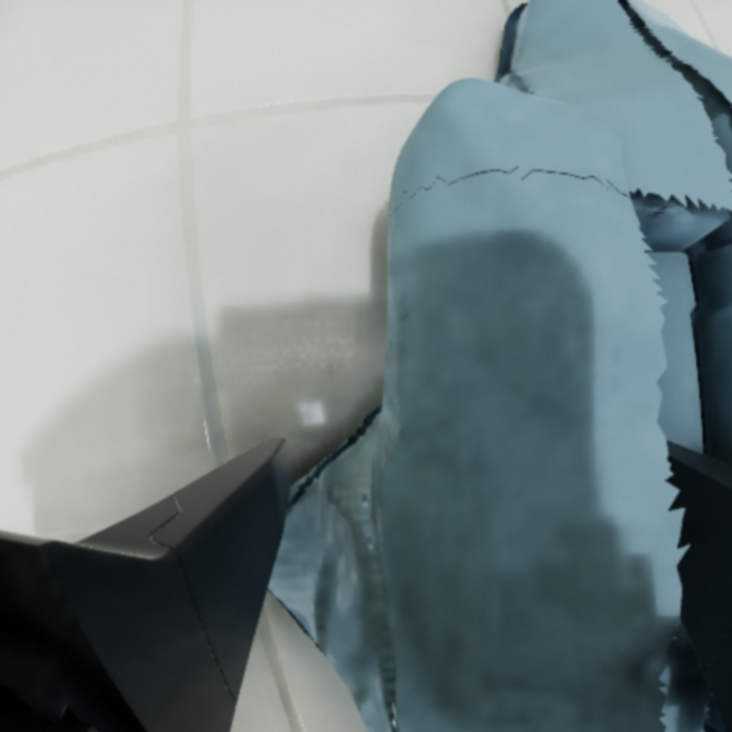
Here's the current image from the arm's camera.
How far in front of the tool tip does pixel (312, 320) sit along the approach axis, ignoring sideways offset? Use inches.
1.1 in or so.
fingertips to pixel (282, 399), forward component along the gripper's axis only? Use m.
0.019 m or so.
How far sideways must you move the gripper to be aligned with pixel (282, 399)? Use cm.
About 4.1 cm left, I think.
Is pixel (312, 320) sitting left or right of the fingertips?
Pixel (312, 320)? left.
